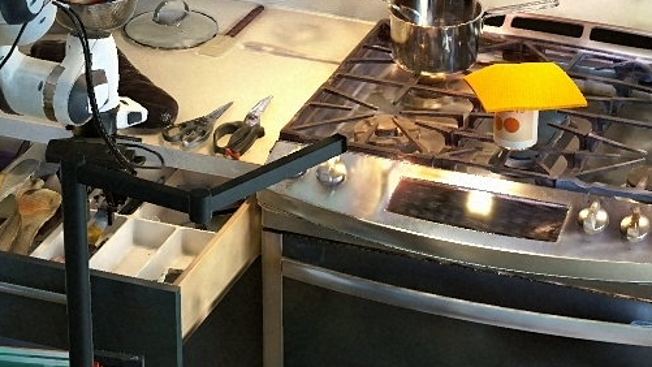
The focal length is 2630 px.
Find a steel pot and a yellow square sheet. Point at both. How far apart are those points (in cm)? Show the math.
Steel pot: at (444, 43), depth ≈ 460.7 cm
Yellow square sheet: at (505, 90), depth ≈ 433.5 cm
Offset across the image ≈ 12.6 cm
Depth offset = 460.7 - 433.5 = 27.2 cm
Distance = sqrt(offset across the image^2 + depth offset^2) = sqrt(12.6^2 + 27.2^2) = 30.0 cm
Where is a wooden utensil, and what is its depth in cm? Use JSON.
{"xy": [14, 219], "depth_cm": 448.6}
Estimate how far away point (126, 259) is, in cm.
445.8
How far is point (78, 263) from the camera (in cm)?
362.5
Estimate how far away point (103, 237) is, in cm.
452.6
